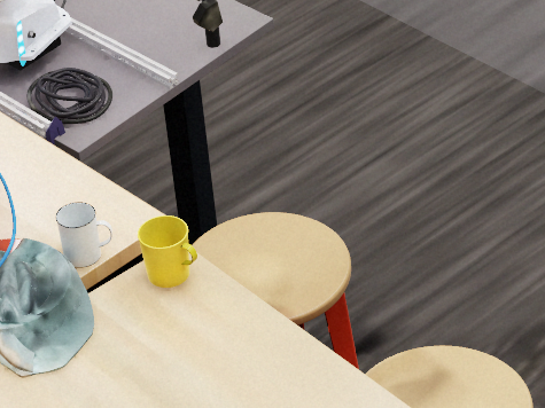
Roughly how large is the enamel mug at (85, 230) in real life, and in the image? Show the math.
Actual size ≈ 11.7 cm
Edge pixels: (79, 201), (92, 264)
Size in pixels = √((92 - 79)² + (264 - 201)²) = 64 px
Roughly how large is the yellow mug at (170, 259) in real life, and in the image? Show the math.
Actual size ≈ 12.9 cm
Edge pixels: (159, 215), (177, 285)
Size in pixels = √((177 - 159)² + (285 - 215)²) = 72 px
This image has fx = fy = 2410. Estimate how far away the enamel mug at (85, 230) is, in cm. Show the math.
Distance = focal length · actual size / size in pixels = 2410 · 11.7 / 64 = 440.6 cm
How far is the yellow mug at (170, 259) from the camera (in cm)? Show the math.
Distance = focal length · actual size / size in pixels = 2410 · 12.9 / 72 = 431.8 cm
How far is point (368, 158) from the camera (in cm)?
623.8
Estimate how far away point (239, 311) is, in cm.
423.6
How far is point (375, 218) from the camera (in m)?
6.037
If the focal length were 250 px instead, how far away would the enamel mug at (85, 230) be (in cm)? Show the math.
Distance = focal length · actual size / size in pixels = 250 · 11.7 / 64 = 45.7 cm
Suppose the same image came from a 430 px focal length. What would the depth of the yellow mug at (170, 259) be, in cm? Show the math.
Distance = focal length · actual size / size in pixels = 430 · 12.9 / 72 = 77.0 cm
